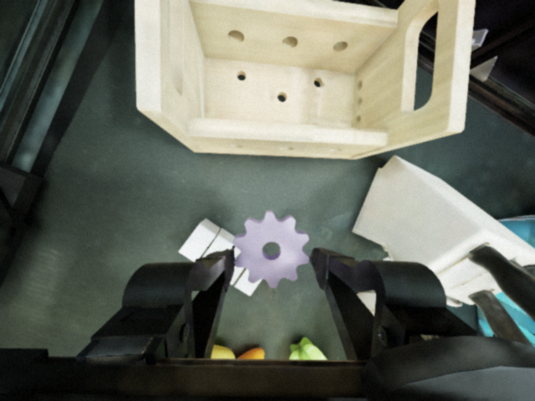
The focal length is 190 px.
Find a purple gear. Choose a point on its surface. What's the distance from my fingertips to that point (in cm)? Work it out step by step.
Where the fingertips would meet: pixel (271, 256), depth ≈ 14.2 cm
Purple gear: pixel (277, 229), depth ≈ 13.1 cm
Forward = object depth − fingertip depth = 13.1 − 14.2 = -1.1 cm
Right of the fingertips ≈ 0.4 cm
Down from the fingertips ≈ -2.1 cm
Total distance = √(forward² + right² + down²) = √((-1.1)² + 0.4² + (-2.1)²) = 2.4 cm
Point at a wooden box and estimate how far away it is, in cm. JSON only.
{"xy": [277, 50], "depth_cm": 20.2}
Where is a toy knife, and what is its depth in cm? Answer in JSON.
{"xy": [503, 268], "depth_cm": 11.3}
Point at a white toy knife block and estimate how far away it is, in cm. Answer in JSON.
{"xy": [433, 241], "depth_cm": 15.3}
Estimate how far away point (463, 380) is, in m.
0.028
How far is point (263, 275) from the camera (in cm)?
13.4
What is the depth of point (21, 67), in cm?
18.5
